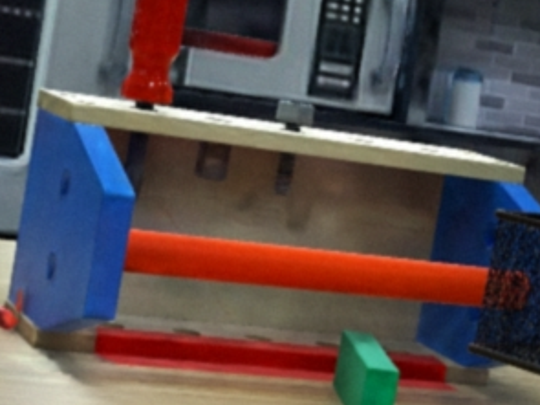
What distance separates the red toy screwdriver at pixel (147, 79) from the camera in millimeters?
884
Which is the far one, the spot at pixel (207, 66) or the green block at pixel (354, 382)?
spot at pixel (207, 66)
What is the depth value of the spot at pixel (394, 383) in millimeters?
804
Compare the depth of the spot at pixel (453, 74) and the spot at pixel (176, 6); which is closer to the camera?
spot at pixel (176, 6)
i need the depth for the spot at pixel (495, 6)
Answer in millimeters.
1832
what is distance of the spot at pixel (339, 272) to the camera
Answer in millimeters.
859
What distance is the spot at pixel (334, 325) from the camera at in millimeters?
989
